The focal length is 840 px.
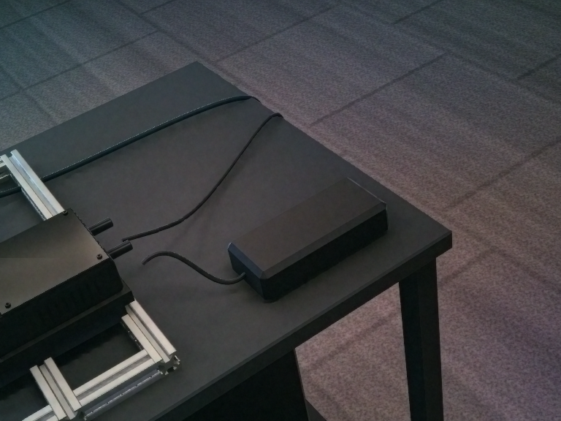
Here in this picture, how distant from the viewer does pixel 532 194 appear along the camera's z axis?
74.07 inches

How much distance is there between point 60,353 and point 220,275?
0.157 m

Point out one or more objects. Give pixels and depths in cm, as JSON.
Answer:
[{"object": "power supply brick", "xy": [336, 212], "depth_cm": 75.8}]

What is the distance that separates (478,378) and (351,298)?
2.865 ft

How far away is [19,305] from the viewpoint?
651 millimetres

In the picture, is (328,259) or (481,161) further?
(481,161)

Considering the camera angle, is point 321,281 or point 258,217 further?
point 258,217

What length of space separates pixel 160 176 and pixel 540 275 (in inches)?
40.62

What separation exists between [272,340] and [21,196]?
369 millimetres

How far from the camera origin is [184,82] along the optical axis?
41.36 inches

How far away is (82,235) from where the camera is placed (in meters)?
0.704

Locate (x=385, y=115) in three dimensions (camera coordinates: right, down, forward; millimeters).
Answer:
(274, -248, 2211)

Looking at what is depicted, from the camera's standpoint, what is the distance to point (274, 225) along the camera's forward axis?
75.7 cm

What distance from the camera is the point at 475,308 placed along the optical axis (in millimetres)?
1648

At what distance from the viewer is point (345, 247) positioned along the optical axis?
751mm

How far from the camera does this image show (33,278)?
2.208ft

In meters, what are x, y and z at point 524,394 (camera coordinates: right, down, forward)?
(0.426, 0.321, 1.478)

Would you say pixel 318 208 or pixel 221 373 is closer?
pixel 221 373
